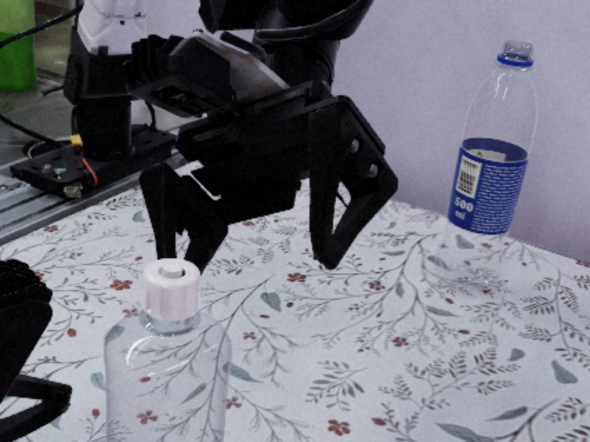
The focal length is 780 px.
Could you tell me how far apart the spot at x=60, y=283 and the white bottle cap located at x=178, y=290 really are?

363 millimeters

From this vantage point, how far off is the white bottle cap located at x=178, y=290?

365 millimeters

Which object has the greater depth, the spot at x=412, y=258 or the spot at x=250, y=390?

The spot at x=412, y=258

